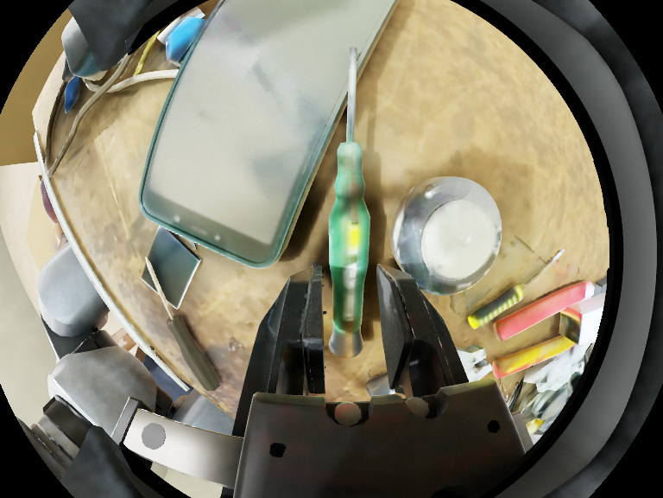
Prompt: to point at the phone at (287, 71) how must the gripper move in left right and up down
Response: Left 0.024 m, then up 0.083 m.

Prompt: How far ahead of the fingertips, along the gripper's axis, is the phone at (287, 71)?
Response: 0.013 m.

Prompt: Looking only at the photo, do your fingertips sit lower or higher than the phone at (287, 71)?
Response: Lower.

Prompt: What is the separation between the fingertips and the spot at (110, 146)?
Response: 0.158 m.

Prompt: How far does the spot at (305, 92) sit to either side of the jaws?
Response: Left 0.017 m.

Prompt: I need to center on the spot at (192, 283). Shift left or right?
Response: Left.

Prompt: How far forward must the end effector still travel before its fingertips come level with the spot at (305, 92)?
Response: 0.011 m.

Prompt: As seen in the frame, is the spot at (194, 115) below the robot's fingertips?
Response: No.

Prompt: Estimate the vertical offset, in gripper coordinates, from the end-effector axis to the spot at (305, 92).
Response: Up 0.073 m.

